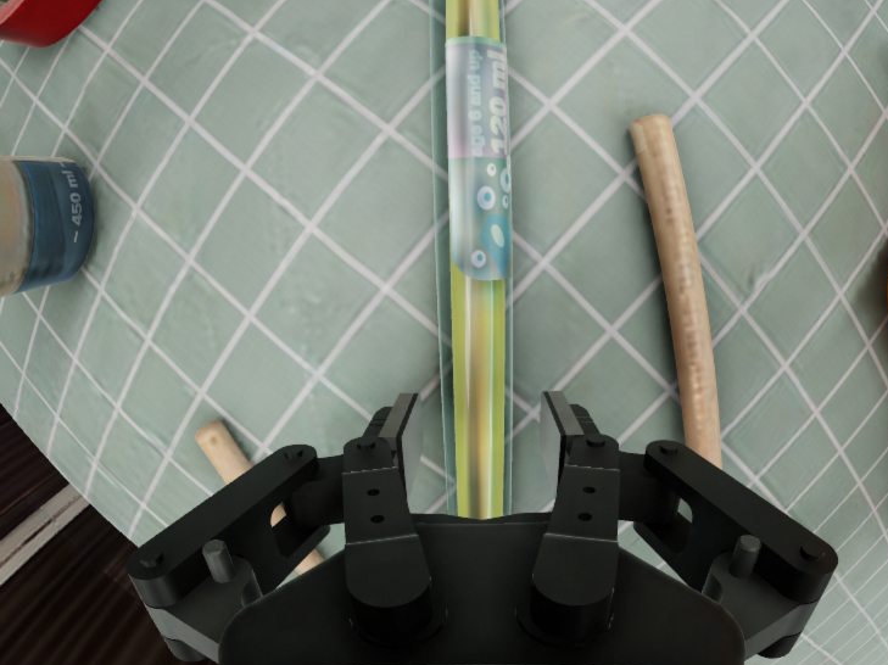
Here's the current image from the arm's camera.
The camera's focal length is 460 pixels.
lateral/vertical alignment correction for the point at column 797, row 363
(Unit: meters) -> Right 0.150 m / up 0.012 m
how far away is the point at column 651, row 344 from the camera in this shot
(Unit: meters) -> 0.177 m
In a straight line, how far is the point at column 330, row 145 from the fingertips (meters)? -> 0.118 m
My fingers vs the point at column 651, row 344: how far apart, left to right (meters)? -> Right 0.069 m
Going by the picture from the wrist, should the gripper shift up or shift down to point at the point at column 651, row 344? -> Up
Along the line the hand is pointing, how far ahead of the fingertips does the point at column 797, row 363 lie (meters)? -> 0.031 m
